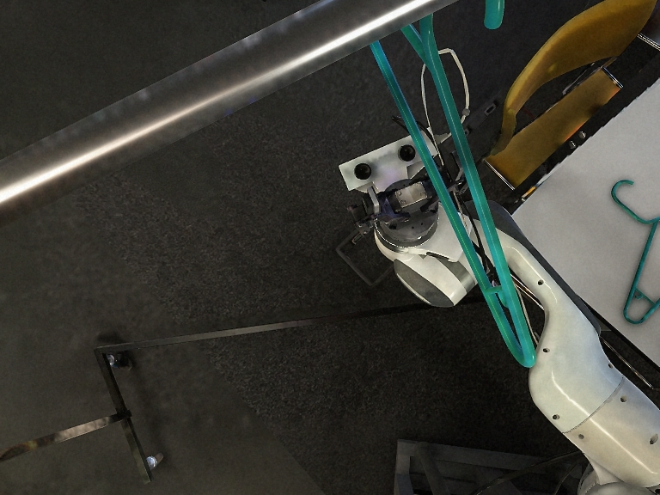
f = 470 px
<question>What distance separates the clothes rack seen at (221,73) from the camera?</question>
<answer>Looking through the camera, the clothes rack seen at (221,73) is about 19.6 cm away.</answer>
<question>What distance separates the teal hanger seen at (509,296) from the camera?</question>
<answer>Looking through the camera, the teal hanger seen at (509,296) is about 33.3 cm away.</answer>
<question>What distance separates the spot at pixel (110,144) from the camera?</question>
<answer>Looking through the camera, the spot at pixel (110,144) is about 19.8 cm away.</answer>
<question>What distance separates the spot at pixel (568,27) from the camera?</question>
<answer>Looking through the camera, the spot at pixel (568,27) is about 110.5 cm away.</answer>
